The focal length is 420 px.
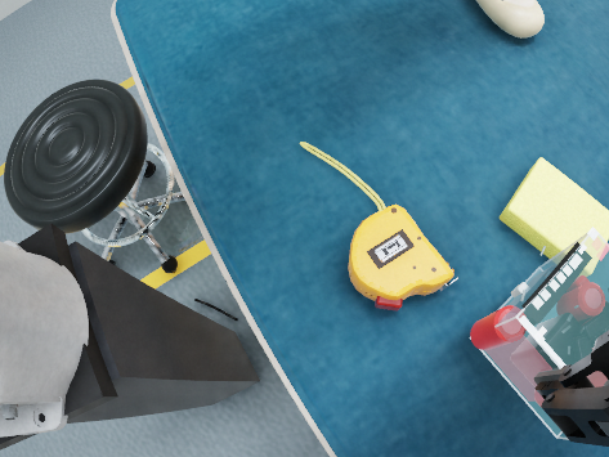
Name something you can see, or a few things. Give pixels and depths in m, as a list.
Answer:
- yellow tape measure (381, 245): 0.312 m
- stool (101, 142): 0.747 m

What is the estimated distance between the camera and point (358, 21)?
17.69 inches

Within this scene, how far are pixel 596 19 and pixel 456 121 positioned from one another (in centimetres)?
32.3

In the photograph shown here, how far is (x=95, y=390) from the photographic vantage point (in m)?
0.302

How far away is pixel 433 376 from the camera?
12.30 inches

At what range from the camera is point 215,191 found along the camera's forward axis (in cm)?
38.3

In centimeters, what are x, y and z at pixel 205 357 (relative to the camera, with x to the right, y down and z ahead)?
(-15.9, 20.4, 64.1)

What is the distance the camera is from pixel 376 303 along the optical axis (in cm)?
31.0

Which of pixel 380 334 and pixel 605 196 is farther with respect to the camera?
pixel 605 196

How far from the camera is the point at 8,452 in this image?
0.949 meters

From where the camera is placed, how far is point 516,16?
0.394 metres

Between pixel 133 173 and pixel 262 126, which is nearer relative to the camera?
pixel 262 126

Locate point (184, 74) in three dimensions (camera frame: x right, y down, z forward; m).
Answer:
(-0.135, -0.170, 0.437)

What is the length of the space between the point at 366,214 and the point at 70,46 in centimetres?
170.3

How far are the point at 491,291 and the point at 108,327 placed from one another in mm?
344

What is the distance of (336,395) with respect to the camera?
314 millimetres

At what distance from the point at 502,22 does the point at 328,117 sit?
0.791 ft
